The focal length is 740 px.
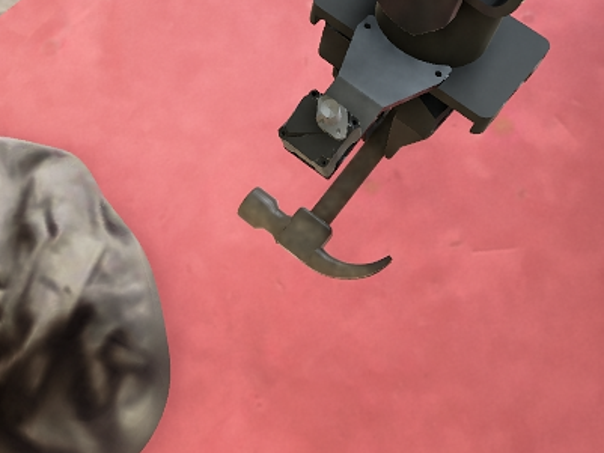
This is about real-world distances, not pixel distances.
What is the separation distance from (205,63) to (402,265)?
197 millimetres

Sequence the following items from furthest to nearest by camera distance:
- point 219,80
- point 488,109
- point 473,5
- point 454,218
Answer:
point 219,80
point 454,218
point 488,109
point 473,5

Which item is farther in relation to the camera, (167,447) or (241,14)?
(241,14)

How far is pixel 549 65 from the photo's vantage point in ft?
1.640

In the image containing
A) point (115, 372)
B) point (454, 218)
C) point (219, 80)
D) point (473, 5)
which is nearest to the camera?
point (473, 5)

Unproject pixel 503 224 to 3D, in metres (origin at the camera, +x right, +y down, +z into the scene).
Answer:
(0.131, -0.001, 0.480)

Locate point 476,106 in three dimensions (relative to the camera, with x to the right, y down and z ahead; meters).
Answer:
(0.078, -0.054, 0.332)

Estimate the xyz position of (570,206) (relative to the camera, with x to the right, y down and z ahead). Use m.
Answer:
(0.174, -0.013, 0.480)

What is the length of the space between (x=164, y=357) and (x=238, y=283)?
0.221 feet

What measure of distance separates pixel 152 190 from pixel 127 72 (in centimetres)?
8.9

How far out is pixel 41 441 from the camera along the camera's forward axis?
1.457 feet

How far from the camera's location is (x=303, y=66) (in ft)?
1.681

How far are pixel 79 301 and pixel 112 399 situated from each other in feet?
0.207

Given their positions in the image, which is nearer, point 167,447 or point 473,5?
point 473,5

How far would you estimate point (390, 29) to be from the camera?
0.336 m

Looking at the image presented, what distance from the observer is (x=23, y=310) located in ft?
1.463

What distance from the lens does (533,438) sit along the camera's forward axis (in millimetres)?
453

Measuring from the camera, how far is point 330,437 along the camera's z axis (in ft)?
1.513

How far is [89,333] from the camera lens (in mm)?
450

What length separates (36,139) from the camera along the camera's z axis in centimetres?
51.6

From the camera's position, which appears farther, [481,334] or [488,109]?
[481,334]

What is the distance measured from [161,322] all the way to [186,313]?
0.023m

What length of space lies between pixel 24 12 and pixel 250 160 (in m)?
0.204
